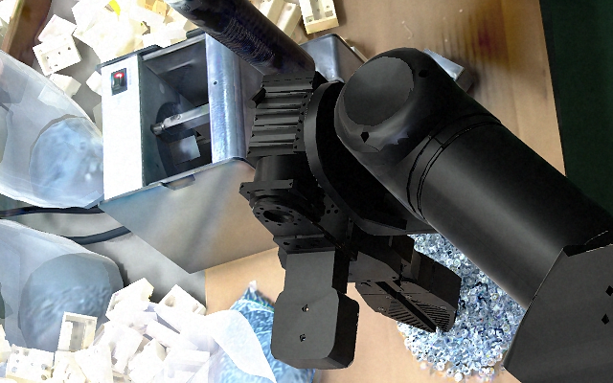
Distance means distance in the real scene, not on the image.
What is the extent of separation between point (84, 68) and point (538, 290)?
2.708ft

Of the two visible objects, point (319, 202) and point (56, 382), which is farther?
point (56, 382)

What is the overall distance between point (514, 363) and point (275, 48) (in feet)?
1.377

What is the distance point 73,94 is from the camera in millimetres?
1876

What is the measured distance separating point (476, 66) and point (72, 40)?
0.401m

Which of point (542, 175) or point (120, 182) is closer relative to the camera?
point (542, 175)

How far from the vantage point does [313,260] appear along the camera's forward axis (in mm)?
1386

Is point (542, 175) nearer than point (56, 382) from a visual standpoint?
Yes

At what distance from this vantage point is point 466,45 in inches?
66.95

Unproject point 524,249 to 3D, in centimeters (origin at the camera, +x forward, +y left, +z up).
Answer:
(121.3, -12.4, -3.3)

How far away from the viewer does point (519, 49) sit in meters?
1.675

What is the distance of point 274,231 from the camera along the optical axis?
4.516 feet

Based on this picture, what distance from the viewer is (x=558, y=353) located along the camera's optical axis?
114.4 cm

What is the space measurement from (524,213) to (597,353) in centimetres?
12.4

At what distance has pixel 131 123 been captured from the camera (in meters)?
1.645

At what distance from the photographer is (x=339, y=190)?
134.8 centimetres

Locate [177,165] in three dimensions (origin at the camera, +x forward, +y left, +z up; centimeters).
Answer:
(167.8, 10.1, 2.1)
